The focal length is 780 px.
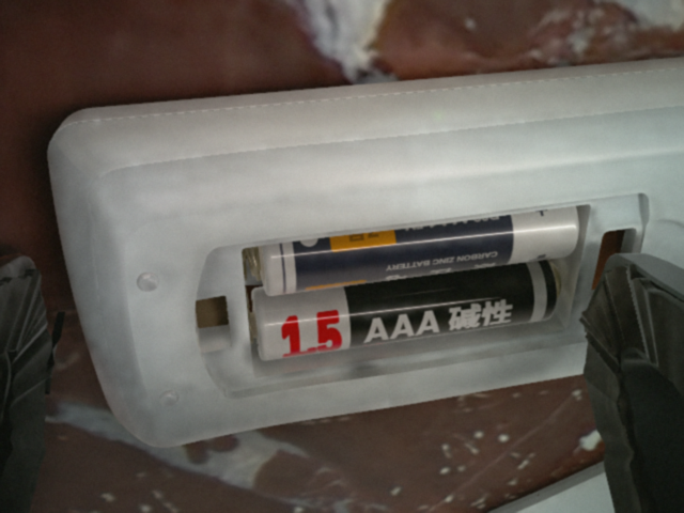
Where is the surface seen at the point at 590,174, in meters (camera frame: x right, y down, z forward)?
(0.032, -0.010, 0.100)

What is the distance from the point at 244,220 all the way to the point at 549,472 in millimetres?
104

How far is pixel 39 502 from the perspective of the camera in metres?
0.14

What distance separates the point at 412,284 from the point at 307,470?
57 millimetres

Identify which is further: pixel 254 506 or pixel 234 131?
pixel 254 506

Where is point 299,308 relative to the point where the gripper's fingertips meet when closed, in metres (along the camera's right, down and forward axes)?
(-0.002, 0.002, -0.002)

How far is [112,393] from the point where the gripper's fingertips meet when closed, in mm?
31

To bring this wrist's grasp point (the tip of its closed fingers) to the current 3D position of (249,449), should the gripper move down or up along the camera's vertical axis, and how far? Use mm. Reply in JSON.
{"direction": "down", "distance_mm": 30}

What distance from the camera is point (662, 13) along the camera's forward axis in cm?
11.3

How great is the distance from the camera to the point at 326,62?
0.351 ft

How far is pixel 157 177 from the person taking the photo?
0.09 meters

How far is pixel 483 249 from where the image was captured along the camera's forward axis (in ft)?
0.34

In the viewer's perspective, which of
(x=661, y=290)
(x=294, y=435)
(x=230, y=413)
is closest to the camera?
(x=661, y=290)

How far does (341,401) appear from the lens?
11.3 cm

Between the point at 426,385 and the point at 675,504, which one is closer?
the point at 675,504

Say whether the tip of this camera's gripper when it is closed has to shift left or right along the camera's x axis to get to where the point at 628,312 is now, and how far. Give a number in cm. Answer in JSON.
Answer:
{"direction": "right", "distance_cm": 3.9}

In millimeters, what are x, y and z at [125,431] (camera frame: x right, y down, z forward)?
(-37, 30, 136)

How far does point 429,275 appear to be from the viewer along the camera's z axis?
0.11 meters

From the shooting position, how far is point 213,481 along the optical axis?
0.15 meters

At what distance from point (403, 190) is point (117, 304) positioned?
0.121ft

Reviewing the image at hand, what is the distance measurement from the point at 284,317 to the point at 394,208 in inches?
0.87

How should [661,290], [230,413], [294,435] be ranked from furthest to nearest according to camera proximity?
1. [294,435]
2. [230,413]
3. [661,290]

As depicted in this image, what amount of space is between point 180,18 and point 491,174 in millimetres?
44

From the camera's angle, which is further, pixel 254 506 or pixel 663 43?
pixel 254 506

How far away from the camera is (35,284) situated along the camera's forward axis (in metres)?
0.10

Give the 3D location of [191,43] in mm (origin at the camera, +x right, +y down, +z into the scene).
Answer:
(-20, -28, 102)
